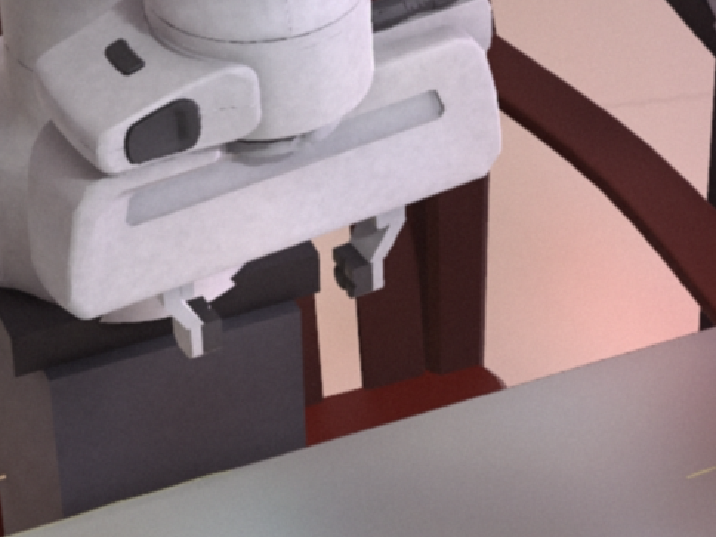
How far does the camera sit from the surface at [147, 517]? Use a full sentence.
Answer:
From where the picture was taken, the surface at [147, 517] is about 1.61 metres away.
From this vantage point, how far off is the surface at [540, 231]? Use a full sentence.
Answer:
The image puts the surface at [540, 231] at a depth of 2.94 metres.
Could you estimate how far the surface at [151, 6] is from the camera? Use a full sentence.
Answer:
The surface at [151, 6] appears at a camera distance of 1.26 metres.
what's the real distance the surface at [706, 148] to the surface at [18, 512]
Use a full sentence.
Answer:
The Euclidean distance from the surface at [706, 148] to the surface at [18, 512] measures 1.29 metres.
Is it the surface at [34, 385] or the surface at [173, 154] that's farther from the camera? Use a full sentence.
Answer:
Of the surface at [34, 385] and the surface at [173, 154], the camera is farther from the surface at [34, 385].
